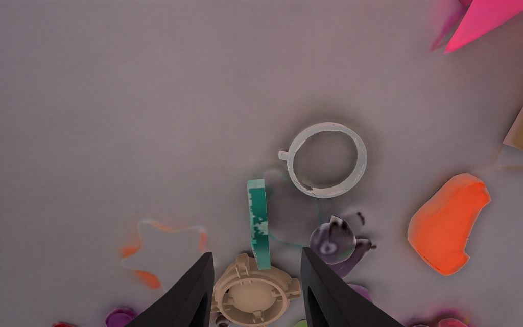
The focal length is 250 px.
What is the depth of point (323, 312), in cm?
7.4
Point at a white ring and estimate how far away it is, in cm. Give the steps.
Position in the image: (360, 166)
Edge pixels: (294, 184), (358, 135)
Size in the image = sqrt((358 - 294)^2 + (184 - 135)^2) = 81 px
Physical size ≈ 4.1 cm
Depth = focal length * physical size / size in the image = 250 * 4.1 / 81 = 12.7 cm
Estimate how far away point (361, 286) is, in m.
0.177
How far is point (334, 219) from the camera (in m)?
0.136
